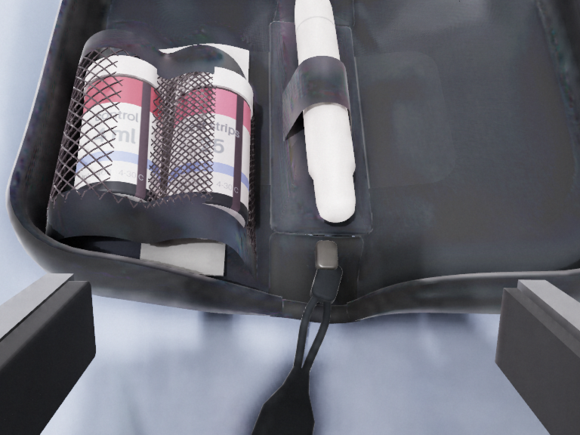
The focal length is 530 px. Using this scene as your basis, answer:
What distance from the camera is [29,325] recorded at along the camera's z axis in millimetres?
63

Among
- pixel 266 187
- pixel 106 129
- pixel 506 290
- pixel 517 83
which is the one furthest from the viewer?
pixel 517 83

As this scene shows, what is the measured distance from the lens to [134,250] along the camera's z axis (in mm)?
169

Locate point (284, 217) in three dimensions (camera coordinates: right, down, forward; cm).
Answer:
(-0.2, 0.0, 17.9)

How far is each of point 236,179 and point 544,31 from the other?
0.479 ft

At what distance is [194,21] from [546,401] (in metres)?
0.197

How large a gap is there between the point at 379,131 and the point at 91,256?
11.3 centimetres

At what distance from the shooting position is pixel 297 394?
149 mm

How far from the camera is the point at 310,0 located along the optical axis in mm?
206

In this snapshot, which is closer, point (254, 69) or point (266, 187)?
point (266, 187)

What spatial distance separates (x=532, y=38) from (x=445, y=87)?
0.043m

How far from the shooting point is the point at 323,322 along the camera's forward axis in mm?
161

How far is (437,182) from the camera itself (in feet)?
0.612

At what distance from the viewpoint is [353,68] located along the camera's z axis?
21.4 cm

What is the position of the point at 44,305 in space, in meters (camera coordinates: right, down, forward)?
(-0.032, 0.012, 0.069)

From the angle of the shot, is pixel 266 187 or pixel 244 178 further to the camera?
pixel 266 187

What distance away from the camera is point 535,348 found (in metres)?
0.069
